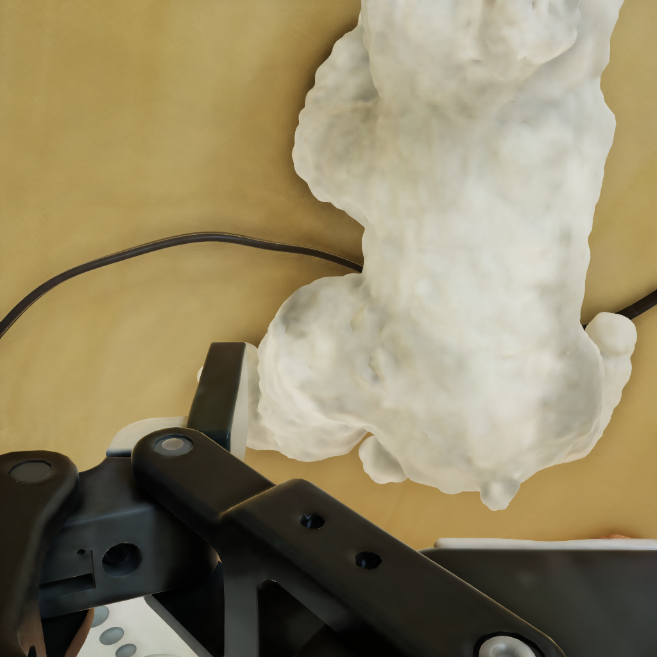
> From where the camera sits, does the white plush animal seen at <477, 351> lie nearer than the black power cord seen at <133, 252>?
yes
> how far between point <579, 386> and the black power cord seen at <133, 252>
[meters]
0.133m
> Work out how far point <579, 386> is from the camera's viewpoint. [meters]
0.212m
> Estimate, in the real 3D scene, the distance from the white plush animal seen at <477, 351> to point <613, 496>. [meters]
0.155m
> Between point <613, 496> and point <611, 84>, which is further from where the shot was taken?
point <613, 496>
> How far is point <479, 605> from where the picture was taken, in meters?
0.078m
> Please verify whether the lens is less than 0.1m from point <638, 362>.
no
